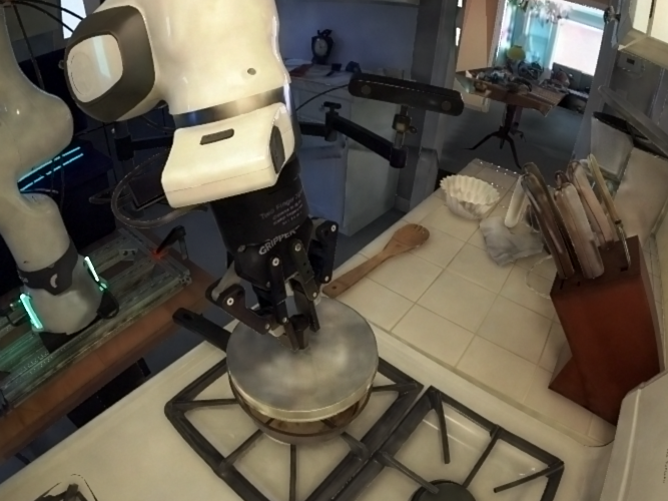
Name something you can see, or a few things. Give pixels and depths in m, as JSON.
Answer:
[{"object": "cupboard door", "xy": [632, 5], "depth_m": 0.183}, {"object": "fluted container", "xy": [477, 200], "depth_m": 0.860}, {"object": "crumpled grey sheet", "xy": [500, 253], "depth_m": 0.697}, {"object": "burner grate", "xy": [243, 487], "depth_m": 0.349}, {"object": "knife", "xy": [585, 254], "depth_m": 0.354}]

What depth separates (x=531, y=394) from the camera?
44.8cm

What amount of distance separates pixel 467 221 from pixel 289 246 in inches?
23.79

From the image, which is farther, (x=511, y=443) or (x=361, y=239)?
(x=361, y=239)

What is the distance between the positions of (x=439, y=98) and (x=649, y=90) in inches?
65.42

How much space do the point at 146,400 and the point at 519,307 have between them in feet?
1.957

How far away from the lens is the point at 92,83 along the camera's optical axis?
0.204 metres

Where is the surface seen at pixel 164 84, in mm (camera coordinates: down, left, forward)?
(-106, 111, 209)

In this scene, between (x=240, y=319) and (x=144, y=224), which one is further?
(x=240, y=319)

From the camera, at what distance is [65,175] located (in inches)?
28.88

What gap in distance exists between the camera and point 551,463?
37.3 cm

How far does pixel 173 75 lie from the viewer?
0.661 ft

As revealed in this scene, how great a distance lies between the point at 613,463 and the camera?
0.830ft

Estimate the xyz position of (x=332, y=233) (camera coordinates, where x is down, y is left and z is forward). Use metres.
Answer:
(-0.015, 0.001, 0.338)

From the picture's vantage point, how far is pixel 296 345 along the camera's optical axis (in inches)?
13.40

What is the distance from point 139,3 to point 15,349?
69.5 cm

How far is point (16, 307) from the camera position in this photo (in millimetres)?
547

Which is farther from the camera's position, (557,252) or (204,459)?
(557,252)
